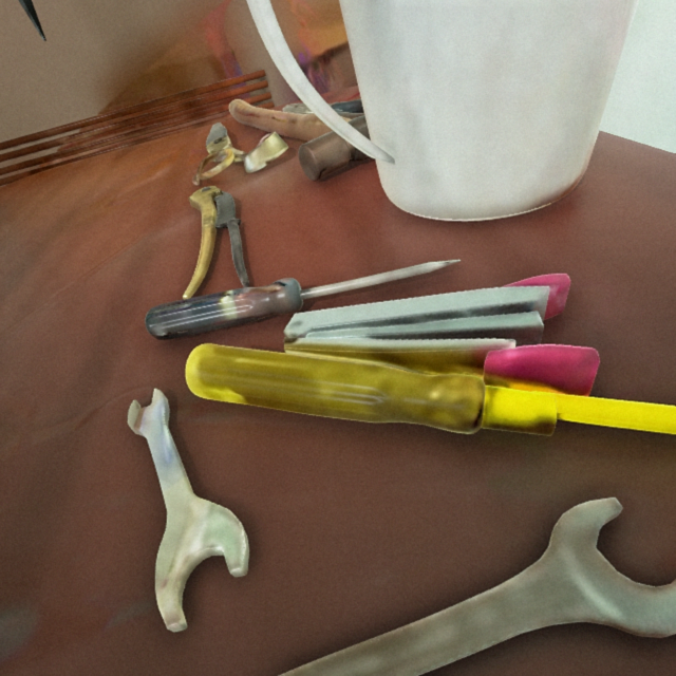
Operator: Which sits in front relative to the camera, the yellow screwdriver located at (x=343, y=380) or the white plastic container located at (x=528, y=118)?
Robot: the yellow screwdriver
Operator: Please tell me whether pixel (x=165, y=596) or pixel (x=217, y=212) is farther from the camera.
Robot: pixel (x=217, y=212)
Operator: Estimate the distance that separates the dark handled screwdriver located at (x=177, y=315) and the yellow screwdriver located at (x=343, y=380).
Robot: approx. 91 millimeters
